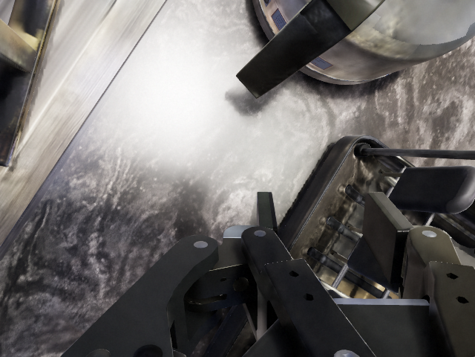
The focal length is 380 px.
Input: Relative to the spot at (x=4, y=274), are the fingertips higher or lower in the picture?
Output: Higher.
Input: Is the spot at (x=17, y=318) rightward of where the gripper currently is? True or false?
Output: False.
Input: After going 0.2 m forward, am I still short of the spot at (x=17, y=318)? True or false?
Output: False.
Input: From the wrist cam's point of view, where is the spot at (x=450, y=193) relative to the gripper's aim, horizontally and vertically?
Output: 0.067 m to the right, then 0.002 m up.
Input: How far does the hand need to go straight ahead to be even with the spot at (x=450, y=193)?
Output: 0.017 m.
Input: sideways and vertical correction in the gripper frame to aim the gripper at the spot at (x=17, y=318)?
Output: 0.209 m to the left, then 0.132 m down.
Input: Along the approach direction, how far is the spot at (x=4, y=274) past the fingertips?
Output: 0.088 m.
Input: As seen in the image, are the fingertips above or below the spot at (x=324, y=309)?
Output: Above.
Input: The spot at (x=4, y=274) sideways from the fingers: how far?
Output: 0.217 m to the left.
